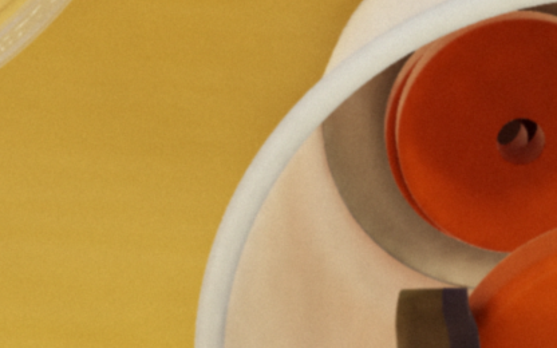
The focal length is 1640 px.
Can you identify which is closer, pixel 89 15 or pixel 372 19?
pixel 372 19

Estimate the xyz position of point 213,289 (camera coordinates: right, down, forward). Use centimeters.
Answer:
(-0.7, 1.2, 17.3)

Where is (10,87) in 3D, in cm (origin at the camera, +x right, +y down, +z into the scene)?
(-4.5, -1.5, 27.9)

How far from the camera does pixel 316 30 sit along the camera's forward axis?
0.275m

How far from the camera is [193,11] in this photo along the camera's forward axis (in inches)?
10.81

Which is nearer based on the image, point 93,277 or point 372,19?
point 372,19

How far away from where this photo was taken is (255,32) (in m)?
0.276

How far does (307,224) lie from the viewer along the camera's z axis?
24.5cm

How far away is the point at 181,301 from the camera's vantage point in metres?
0.291

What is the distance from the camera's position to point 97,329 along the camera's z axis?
293 mm

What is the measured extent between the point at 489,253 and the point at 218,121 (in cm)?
5.1

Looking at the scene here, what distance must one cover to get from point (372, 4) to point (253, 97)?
0.132 ft

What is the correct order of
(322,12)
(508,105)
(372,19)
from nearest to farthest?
(372,19)
(508,105)
(322,12)

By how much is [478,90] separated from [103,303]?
82mm

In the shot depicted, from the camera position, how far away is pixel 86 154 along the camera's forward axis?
283 millimetres

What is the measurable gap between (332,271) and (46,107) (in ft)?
0.202

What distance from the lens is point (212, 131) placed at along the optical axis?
28.1 cm
